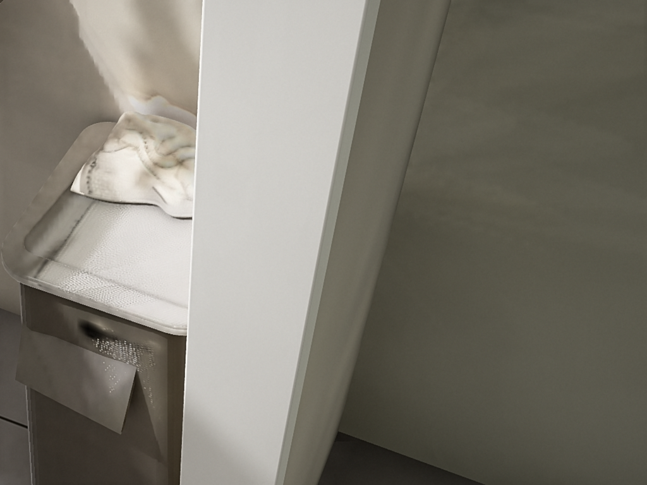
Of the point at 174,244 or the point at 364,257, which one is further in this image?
the point at 174,244

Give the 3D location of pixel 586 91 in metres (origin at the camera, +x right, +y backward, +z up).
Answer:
(0.335, -1.328, 0.193)

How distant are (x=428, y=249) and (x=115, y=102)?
540 millimetres

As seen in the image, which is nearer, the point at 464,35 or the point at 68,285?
the point at 464,35

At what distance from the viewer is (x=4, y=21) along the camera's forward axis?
1.578 meters

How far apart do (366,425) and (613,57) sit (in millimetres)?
988

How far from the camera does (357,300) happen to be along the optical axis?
144.4 centimetres

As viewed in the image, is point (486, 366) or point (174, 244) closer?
point (174, 244)

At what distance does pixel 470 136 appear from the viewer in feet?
4.726

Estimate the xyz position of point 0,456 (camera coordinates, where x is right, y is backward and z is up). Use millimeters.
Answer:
(-604, -1946, -400)

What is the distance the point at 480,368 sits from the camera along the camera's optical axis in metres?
1.789

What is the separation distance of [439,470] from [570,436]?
12.18 inches

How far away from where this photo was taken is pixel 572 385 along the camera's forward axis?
1742mm

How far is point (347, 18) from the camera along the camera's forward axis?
63.2cm

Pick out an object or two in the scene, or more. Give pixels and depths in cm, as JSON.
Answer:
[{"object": "crumpled cream cloth", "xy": [128, 160], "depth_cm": 153.0}]

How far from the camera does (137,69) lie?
5.112 ft

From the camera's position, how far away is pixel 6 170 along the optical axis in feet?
6.018

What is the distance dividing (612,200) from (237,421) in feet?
2.264
